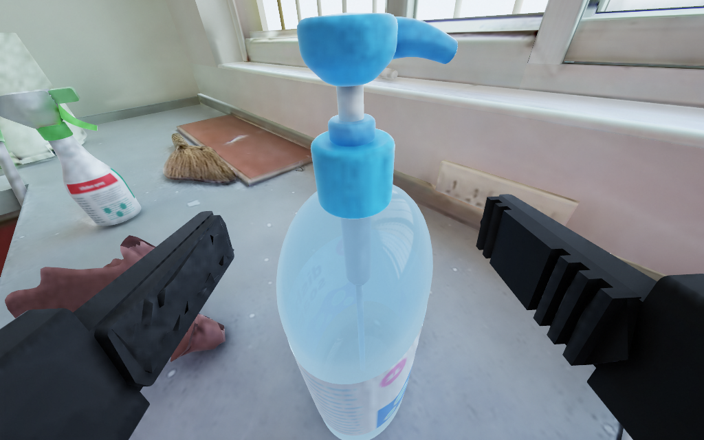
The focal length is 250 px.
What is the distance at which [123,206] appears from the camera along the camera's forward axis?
459mm

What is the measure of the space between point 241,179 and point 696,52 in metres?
0.700

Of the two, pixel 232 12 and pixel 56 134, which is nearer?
pixel 56 134

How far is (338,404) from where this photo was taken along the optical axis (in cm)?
13.7

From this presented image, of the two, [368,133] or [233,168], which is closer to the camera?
[368,133]

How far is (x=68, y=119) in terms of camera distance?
38.2cm

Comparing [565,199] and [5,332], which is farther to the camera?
[565,199]

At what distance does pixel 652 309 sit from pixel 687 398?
10 millimetres

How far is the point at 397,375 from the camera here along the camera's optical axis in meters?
0.138

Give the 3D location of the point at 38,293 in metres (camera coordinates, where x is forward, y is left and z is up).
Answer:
(0.214, 0.269, -0.063)

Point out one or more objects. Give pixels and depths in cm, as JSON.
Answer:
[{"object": "blue soap bottle", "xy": [361, 326], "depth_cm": 9.8}, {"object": "small straw broom", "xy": [177, 163], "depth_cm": 62.2}, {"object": "spray bottle", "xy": [104, 192], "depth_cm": 43.0}, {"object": "reddish-brown board", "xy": [238, 145], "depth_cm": 71.9}, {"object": "window sash", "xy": [665, 31], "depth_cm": 27.6}]

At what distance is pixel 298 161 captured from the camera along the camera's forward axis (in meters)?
0.614

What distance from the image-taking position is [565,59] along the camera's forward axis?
0.341m

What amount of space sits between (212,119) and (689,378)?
115.9 centimetres

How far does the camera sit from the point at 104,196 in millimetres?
432

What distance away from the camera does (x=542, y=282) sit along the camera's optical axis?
0.050 m

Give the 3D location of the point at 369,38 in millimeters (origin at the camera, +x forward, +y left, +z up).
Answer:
(71, -5, 51)

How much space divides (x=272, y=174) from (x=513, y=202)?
57.3 cm
